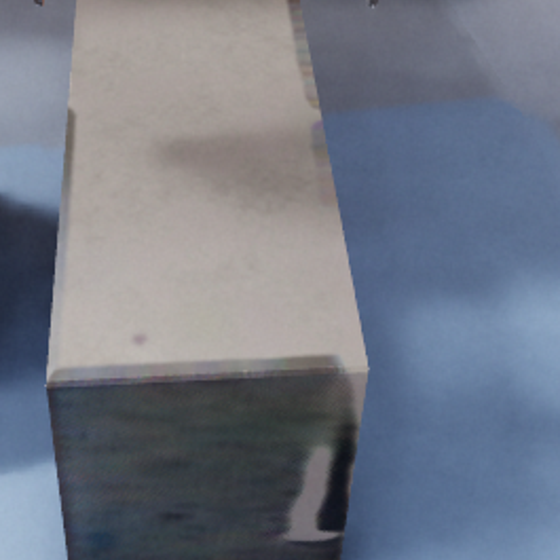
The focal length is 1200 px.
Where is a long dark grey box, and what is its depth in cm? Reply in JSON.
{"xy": [180, 322], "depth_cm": 29.1}
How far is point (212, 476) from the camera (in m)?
0.305
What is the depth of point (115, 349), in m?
0.285
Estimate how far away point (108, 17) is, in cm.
38.0
